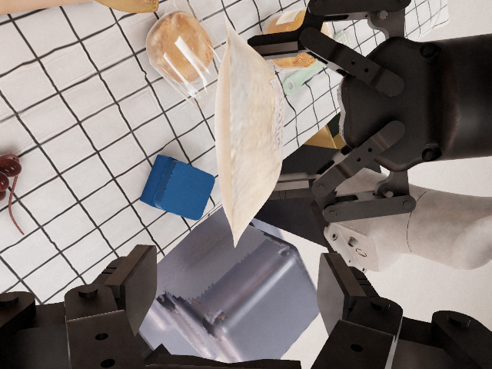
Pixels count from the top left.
camera image wise should i go up or down to be aiming at the bread bun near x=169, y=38 -> up
Is the grapes further left than the gripper is? Yes or no? -> yes
To point my fingers straight at the tan packet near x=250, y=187, up or down in my image? -> up
Along the tool's up/down axis, how far is the grapes from the gripper's pointing line, in millimeters? -> 6 mm up
How much left-right adjustment before the fingers are lined up with the blue block, in millimeters? -> 90 mm left
Along the direction of approach, how far does the bread bun lie ahead of the tips, in millimeters? -> 311 mm
